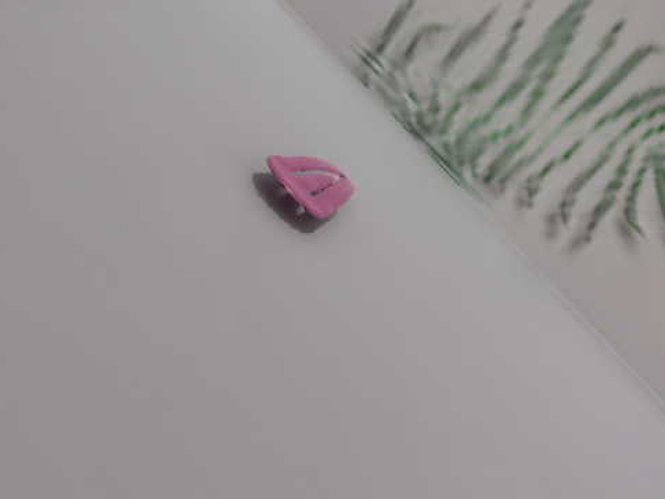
Please give distance of the surface at (234,478) from the surface at (254,362). Measure in centimetres. Roughly is fine. Just the number. 2
How far off is the surface at (532,316) from whoever took this picture, in centimetres? Roughly is fine. Just the number. 23
Looking from the camera, how much further away is the surface at (556,391) than the surface at (146,354), in centimetres? Roughly is fine. Just the number. 11
